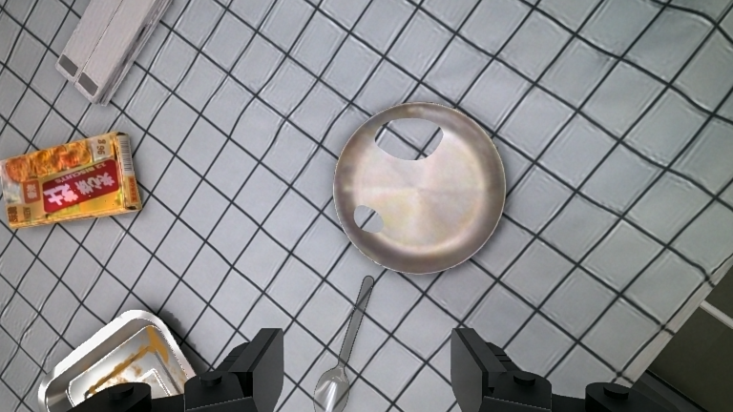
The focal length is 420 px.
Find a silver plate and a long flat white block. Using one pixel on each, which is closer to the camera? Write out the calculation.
Silver plate: pixel (436, 199), depth ≈ 34.5 cm
Long flat white block: pixel (99, 37), depth ≈ 40.3 cm
Comparison: 34.5 < 40.3
Closer: silver plate
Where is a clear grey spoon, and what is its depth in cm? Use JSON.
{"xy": [332, 387], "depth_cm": 37.1}
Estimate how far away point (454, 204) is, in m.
0.341
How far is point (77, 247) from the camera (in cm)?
43.6
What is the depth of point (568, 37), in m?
0.319
